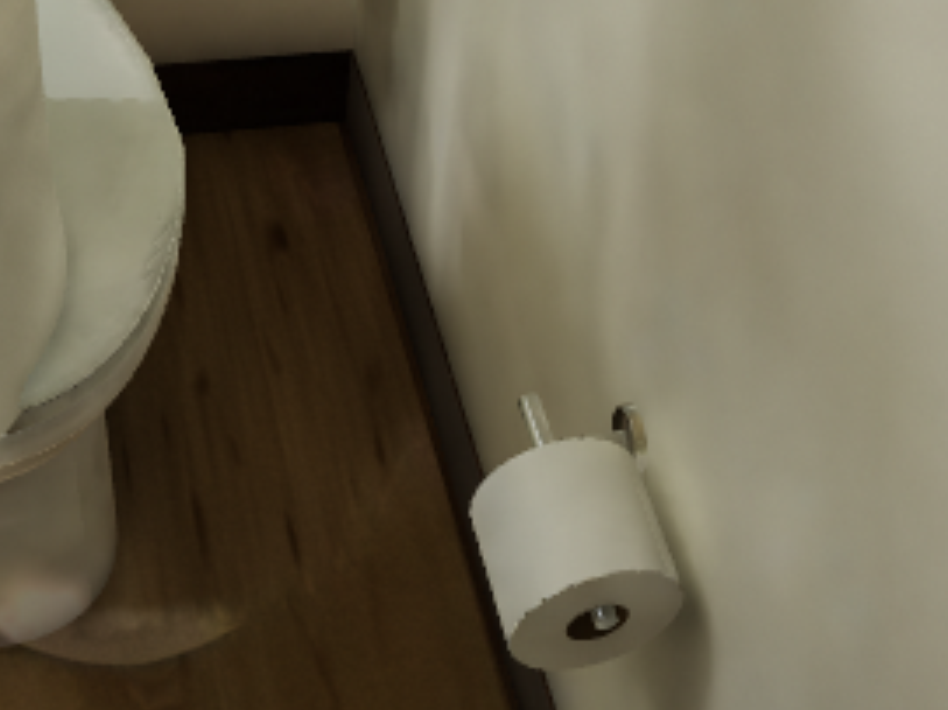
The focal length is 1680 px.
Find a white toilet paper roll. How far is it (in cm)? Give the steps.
Position in the image: (540, 561)
Opposite edges: (538, 448), (609, 660)
Span in the image = sqrt((609 - 538)^2 + (660 - 448)^2) = 224 px
Real span ≈ 15.3 cm
Distance from the camera = focal length * real span / span in the image = 1680 * 15.3 / 224 = 114.8 cm
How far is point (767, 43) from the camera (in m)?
0.908
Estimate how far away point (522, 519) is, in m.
1.074
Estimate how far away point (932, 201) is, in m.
0.758
